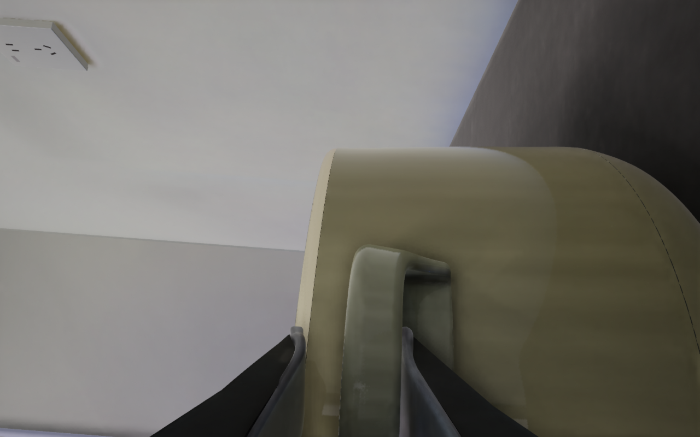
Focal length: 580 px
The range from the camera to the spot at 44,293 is 1651 millimetres.
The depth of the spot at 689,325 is 142 millimetres.
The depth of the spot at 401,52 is 594 millimetres.
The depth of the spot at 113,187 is 1167 millimetres.
